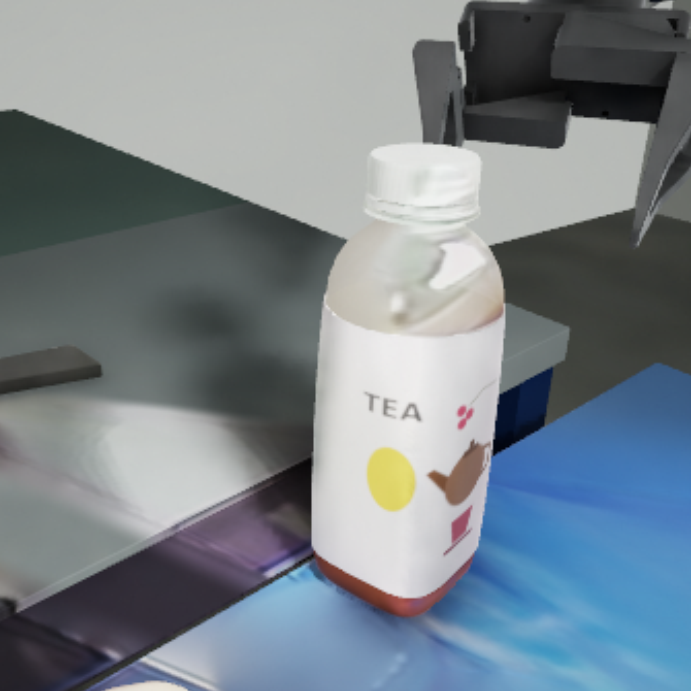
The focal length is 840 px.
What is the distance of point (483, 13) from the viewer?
405 mm

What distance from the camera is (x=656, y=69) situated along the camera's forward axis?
378 mm

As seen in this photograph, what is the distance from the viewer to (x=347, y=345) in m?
0.296

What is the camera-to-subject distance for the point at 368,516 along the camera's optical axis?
1.048ft

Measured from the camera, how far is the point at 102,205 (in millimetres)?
882

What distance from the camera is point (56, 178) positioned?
38.65 inches

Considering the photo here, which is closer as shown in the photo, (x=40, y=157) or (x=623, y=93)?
(x=623, y=93)

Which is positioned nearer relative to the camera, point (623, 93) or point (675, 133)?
point (675, 133)

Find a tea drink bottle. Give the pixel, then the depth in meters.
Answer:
[368, 522], 0.321 meters

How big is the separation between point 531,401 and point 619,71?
0.920 ft

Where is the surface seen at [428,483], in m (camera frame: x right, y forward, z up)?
(0.030, 0.305, -0.050)

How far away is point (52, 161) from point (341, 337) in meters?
0.877

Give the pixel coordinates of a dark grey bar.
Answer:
[48, 366]

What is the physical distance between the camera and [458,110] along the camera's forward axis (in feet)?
1.401

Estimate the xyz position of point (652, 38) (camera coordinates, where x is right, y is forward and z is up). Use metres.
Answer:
(0.134, 0.379, 0.134)

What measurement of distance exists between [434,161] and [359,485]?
0.121 meters

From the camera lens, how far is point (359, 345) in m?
0.292

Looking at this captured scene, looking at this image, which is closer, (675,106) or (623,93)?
(675,106)

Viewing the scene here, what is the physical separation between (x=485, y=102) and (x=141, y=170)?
666 mm
